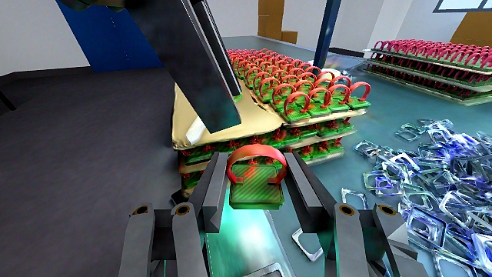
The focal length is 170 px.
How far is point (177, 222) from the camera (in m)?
0.069
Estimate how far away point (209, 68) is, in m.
0.076
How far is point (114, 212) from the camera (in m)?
1.084
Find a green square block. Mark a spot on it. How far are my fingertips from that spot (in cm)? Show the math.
Where the fingertips would meet: at (255, 161), depth: about 14.8 cm
Green square block: at (260, 195), depth: about 13.5 cm
Forward = object depth - fingertip depth = 13.5 - 14.8 = -1.3 cm
Right of the fingertips: about 0.4 cm
Down from the fingertips: about 2.7 cm
Straight-line distance = sqrt(forward^2 + right^2 + down^2) = sqrt((-1.3)^2 + 0.4^2 + 2.7^2) = 3.0 cm
